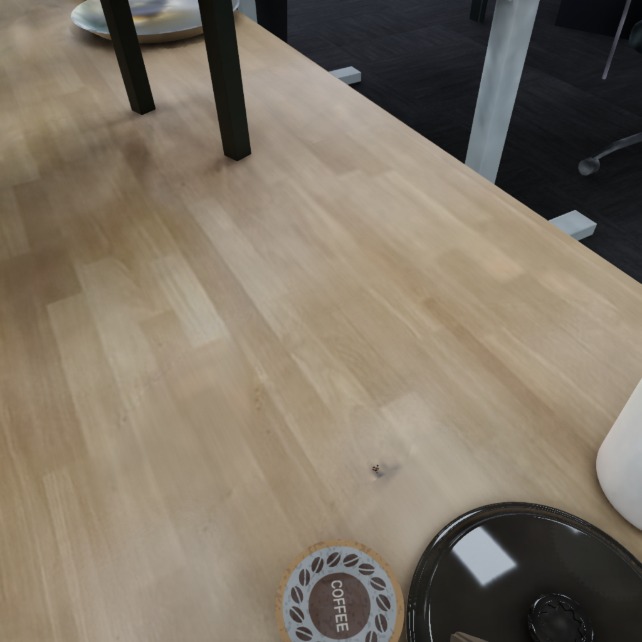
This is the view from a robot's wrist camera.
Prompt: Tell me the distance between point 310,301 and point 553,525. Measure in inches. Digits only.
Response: 8

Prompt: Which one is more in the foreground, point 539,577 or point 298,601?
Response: point 298,601

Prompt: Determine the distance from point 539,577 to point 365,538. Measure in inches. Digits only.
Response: 3

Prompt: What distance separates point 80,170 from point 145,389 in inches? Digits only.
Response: 12

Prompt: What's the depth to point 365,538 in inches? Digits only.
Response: 11

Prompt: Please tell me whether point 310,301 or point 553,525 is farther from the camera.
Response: point 310,301

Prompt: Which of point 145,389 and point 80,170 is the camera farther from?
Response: point 80,170

